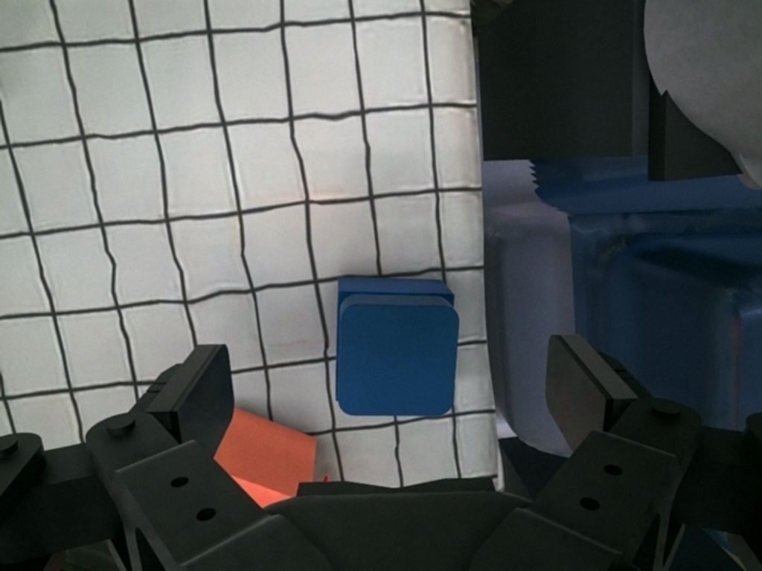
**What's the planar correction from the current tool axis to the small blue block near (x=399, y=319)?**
0.7 cm right / 2.9 cm down

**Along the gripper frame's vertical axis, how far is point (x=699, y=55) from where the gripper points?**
9.5 cm up

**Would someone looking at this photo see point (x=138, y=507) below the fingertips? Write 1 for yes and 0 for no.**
1

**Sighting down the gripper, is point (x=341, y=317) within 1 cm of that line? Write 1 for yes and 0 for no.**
0

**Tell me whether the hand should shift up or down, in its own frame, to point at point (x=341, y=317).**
down

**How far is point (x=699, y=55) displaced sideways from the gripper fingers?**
15.5 cm right

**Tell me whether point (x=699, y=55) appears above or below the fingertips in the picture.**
above

